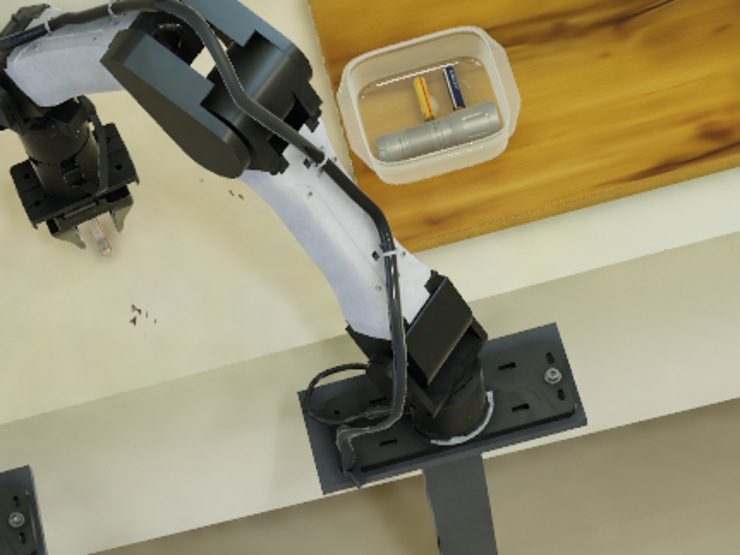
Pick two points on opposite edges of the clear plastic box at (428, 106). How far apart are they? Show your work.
Actual size ~ 15.0 cm
Edges: (345, 130), (515, 81)
Apparent size = sqrt((515 - 345)**2 + (130 - 81)**2) = 177 px
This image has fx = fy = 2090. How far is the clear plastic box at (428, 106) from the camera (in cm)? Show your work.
Depth = focal length * actual size / apparent size = 2090 * 15.0 / 177 = 177.1 cm
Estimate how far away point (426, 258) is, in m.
1.807
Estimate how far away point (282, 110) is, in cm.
146.2
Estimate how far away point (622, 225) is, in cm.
177.9
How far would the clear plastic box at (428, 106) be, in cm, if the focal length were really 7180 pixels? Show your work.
Depth = focal length * actual size / apparent size = 7180 * 15.0 / 177 = 608.5 cm
